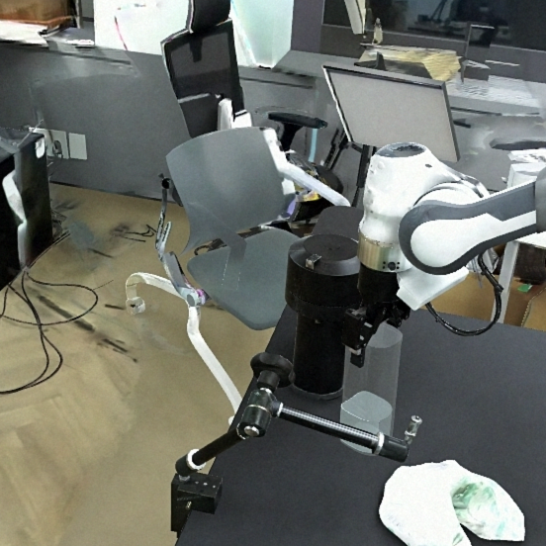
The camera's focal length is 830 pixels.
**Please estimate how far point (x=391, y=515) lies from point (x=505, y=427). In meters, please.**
distance from point (x=391, y=515) to point (x=505, y=427) is roughly 0.36 meters

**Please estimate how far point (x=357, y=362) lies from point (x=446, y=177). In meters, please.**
distance from point (x=357, y=362) to point (x=446, y=177) is roughly 0.33 meters

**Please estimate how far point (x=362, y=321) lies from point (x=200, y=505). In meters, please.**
distance from point (x=362, y=321) to point (x=200, y=505) is roughly 0.39 meters

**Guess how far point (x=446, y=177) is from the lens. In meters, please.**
Point (x=446, y=177) has a depth from the camera of 1.14 meters.

